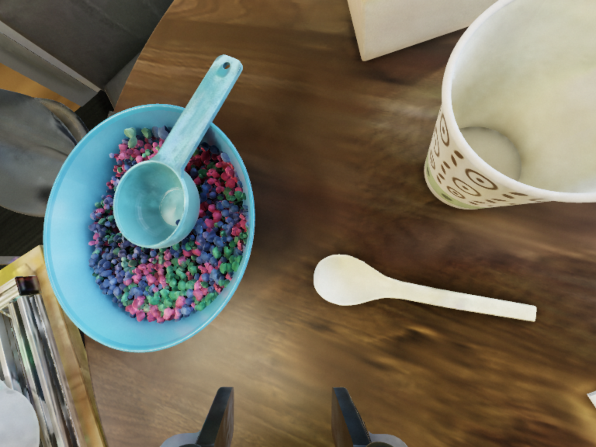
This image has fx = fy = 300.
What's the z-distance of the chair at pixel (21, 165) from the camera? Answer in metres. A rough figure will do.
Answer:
0.98
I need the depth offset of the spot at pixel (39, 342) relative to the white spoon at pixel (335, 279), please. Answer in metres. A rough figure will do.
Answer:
0.28
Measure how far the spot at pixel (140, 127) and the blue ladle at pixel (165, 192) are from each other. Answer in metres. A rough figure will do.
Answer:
0.05
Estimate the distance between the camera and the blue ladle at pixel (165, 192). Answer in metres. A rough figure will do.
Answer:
0.23
